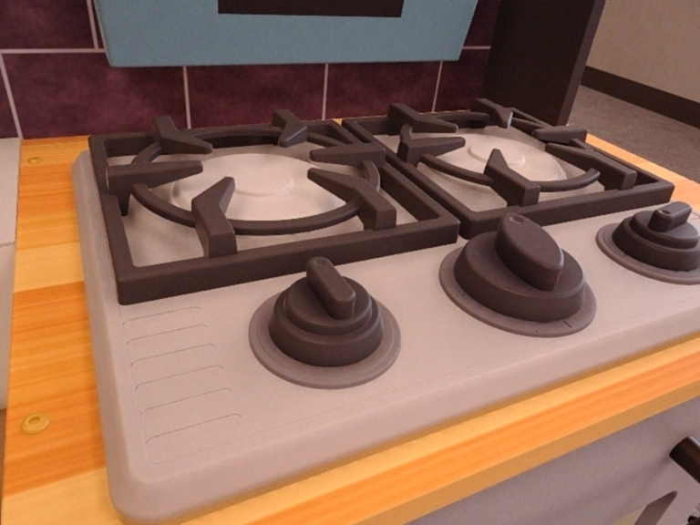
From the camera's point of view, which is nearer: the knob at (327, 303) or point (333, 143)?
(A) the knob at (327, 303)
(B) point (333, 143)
(A) the knob at (327, 303)

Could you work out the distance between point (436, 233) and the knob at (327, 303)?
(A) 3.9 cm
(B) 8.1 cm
(B) 8.1 cm

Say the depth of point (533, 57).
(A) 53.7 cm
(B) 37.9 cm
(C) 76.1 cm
(B) 37.9 cm

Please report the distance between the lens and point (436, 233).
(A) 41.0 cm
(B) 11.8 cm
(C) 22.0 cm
(C) 22.0 cm

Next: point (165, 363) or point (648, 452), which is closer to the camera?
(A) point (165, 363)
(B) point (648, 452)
(A) point (165, 363)

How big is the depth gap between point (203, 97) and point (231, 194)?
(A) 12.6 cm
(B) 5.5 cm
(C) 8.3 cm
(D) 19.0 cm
(A) 12.6 cm

